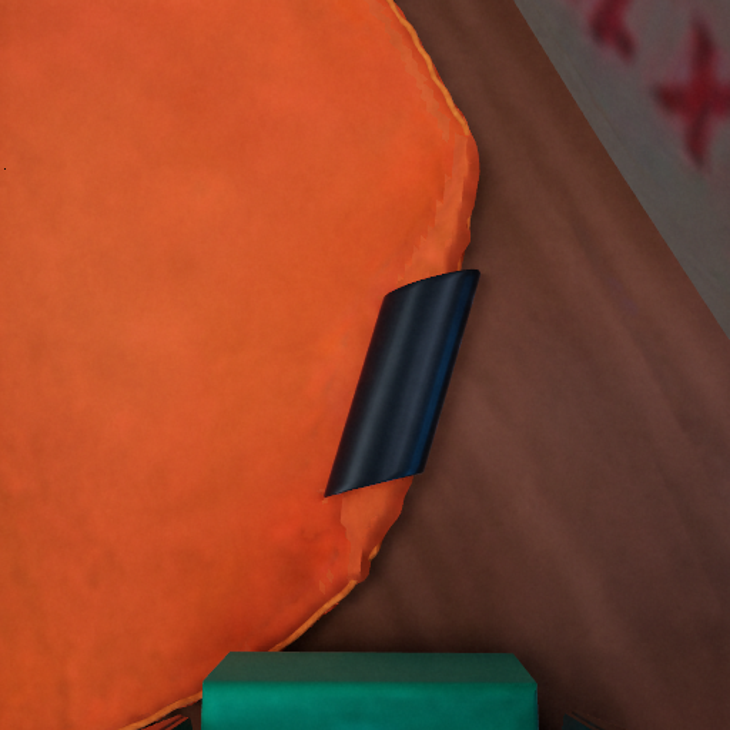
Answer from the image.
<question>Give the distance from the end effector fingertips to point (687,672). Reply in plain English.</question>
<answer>It measures 6.7 cm.</answer>
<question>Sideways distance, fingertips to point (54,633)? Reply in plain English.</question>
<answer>7.4 cm to the left, roughly.</answer>
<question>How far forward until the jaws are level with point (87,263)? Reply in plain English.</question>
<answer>I'd say 7.6 cm.</answer>
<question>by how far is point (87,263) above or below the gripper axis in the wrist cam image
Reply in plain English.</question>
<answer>Point (87,263) is 7.3 cm up.</answer>
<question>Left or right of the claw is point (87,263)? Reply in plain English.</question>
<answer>From what I can see, left.</answer>
